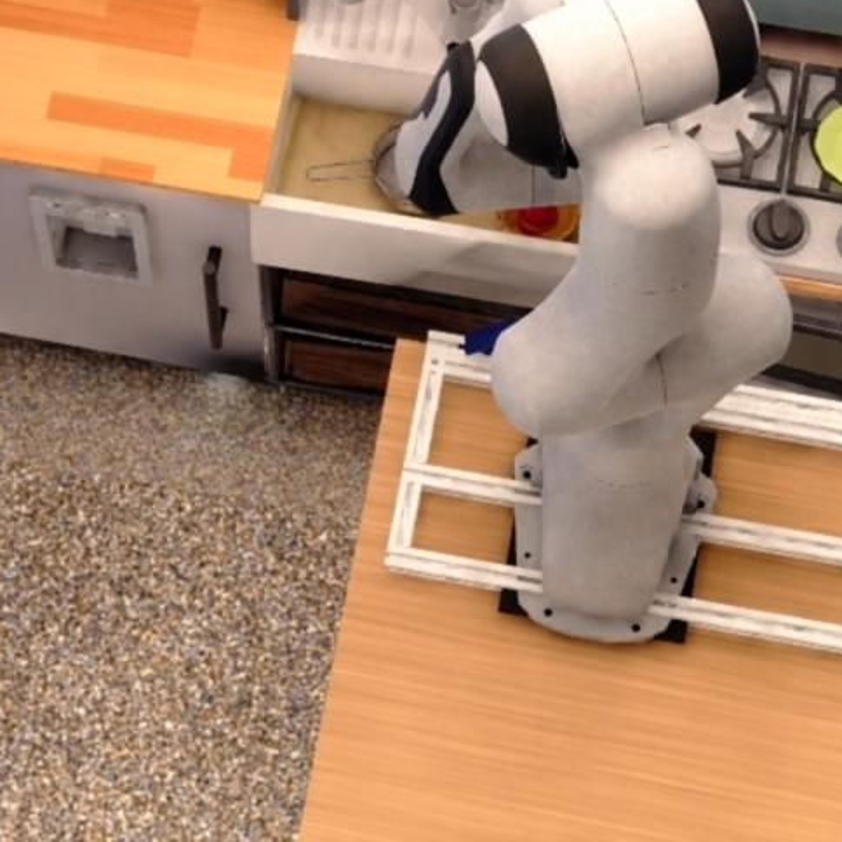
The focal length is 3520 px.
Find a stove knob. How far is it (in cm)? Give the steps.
Position in the image: (769, 225)
Opposite edges: (761, 208), (796, 244)
Size in the image = √((796 − 761)² + (244 − 208)²) = 50 px
Physical size ≈ 4.7 cm
Depth = focal length × physical size / size in the image = 3520 × 4.7 / 50 = 330.9 cm
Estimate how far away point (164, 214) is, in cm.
344.2
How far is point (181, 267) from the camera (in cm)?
355.8
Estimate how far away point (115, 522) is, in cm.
379.4
